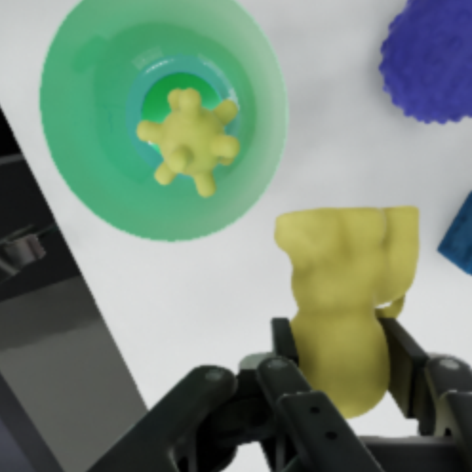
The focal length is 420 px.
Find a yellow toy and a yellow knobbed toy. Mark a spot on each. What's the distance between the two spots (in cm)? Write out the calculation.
Yellow toy: pixel (356, 242), depth ≈ 15.7 cm
Yellow knobbed toy: pixel (185, 132), depth ≈ 27.4 cm
Offset across the image ≈ 11.3 cm
Depth offset = 27.4 − 15.7 = 11.7 cm
Straight-line distance = √(offset across the image² + depth offset²) = √(11.3² + 11.7²) = 16.3 cm
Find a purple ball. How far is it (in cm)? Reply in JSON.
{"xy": [438, 69], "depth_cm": 23.8}
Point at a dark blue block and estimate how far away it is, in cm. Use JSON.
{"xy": [469, 231], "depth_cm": 31.9}
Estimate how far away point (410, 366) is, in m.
0.130
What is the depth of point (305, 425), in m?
0.088
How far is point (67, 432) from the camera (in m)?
1.425
